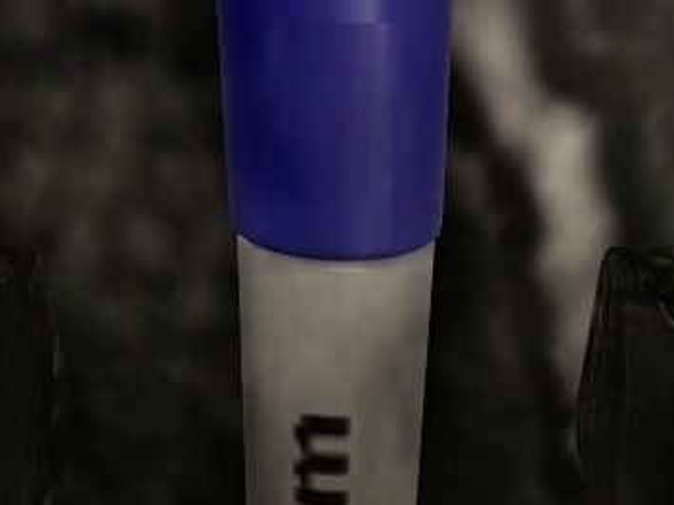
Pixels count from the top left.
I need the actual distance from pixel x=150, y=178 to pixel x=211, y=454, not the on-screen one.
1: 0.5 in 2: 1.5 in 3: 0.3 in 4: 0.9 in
2
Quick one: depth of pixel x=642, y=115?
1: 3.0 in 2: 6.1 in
1
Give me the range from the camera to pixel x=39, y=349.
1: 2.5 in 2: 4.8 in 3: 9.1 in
1
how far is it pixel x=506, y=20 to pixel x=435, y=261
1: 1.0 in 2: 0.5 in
1
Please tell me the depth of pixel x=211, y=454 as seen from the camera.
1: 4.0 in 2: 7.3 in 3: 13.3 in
1
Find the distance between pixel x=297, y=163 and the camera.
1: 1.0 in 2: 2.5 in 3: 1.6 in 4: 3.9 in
2
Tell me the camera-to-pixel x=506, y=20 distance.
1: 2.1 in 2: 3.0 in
2
